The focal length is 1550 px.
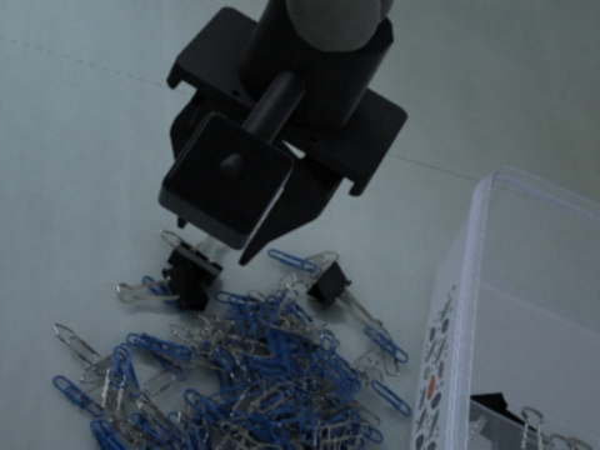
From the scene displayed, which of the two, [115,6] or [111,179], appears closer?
[111,179]

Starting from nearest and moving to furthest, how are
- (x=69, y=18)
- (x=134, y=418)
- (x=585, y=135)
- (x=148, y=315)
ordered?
(x=134, y=418) < (x=148, y=315) < (x=69, y=18) < (x=585, y=135)

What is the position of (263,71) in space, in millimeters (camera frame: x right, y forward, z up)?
(-16, 679, 67)

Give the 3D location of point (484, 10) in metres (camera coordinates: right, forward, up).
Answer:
(0.132, 1.113, 0.154)

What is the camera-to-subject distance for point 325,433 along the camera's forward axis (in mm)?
725

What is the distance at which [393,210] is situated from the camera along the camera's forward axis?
891 mm

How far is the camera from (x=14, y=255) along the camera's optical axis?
2.413 ft

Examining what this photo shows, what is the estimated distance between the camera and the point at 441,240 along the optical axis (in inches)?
35.02

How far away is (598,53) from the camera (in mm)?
1140

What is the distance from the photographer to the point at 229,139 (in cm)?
63.3

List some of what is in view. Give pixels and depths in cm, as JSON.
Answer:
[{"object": "black binder clip", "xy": [205, 271], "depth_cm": 77.0}]

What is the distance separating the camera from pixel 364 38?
0.659m

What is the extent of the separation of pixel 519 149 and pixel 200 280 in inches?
11.94

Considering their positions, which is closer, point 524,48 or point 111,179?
point 111,179

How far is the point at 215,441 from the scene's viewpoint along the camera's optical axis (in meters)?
0.704

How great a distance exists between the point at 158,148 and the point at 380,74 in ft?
0.675

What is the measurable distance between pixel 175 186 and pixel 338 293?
202 mm

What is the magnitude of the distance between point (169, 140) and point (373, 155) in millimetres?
188
